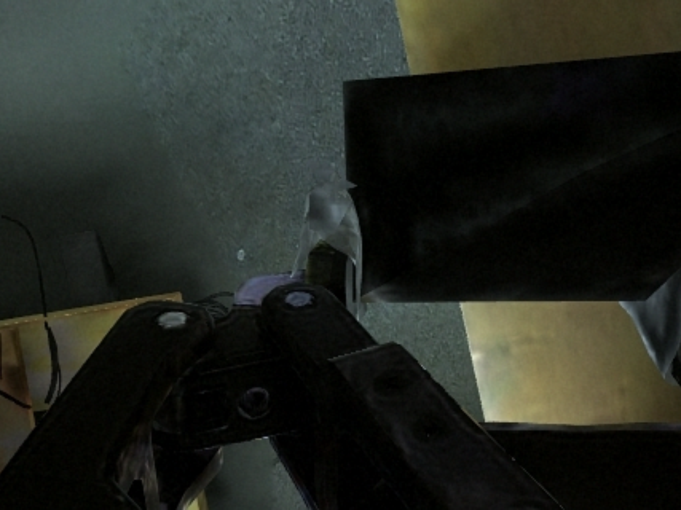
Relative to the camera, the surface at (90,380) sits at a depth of 10 centimeters.
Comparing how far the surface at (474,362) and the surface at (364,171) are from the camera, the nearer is the surface at (364,171).
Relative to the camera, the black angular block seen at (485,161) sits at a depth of 12 centimeters.
